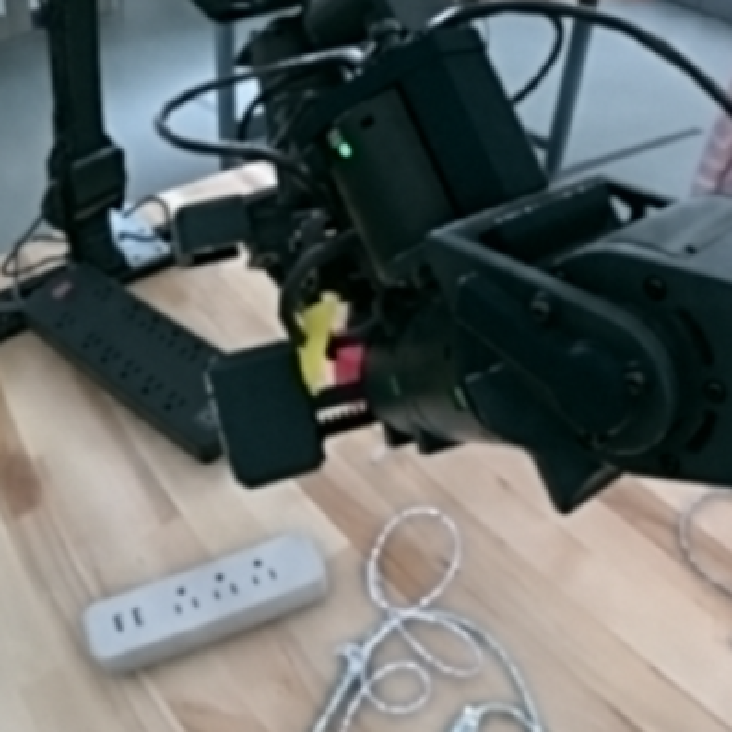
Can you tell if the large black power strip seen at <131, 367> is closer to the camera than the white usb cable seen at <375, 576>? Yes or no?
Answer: no
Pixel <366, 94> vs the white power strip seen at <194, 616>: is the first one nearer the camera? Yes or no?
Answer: yes
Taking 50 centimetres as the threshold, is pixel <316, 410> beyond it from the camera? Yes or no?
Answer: no
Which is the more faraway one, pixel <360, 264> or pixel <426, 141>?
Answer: pixel <360, 264>
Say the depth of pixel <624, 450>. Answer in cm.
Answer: 13.3
